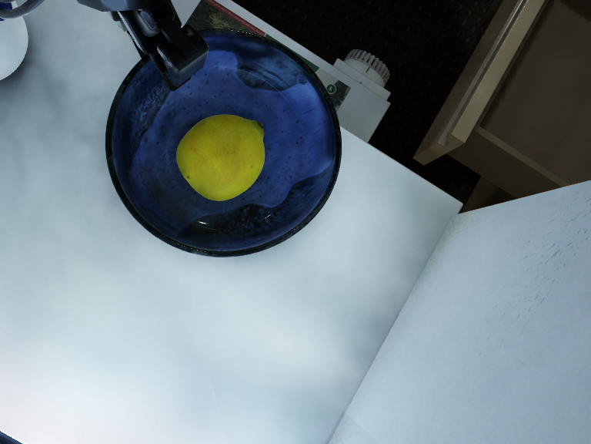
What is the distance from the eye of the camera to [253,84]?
0.58 meters

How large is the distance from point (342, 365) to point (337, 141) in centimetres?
19.9

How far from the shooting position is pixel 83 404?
555 mm

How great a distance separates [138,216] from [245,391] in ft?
0.60

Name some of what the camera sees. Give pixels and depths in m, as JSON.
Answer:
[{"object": "thermostat knob", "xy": [362, 58], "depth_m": 0.808}, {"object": "yellow fruit", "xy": [213, 154], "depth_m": 0.513}]

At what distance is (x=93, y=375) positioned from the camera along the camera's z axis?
21.99 inches

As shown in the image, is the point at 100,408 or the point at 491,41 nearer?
the point at 100,408

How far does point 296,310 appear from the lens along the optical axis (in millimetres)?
588

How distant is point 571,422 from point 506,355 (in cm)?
8.7

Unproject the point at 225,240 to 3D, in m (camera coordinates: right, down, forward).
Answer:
(-0.058, 0.015, 0.553)

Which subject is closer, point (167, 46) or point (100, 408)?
point (167, 46)

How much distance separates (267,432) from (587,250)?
0.33m

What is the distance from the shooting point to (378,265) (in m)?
0.60

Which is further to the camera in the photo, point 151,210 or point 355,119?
point 355,119

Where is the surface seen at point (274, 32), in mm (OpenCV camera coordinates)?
(-25, -221, 778)

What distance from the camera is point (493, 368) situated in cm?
38.0

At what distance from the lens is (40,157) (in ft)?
1.86

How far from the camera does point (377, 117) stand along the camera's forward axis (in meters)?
0.79
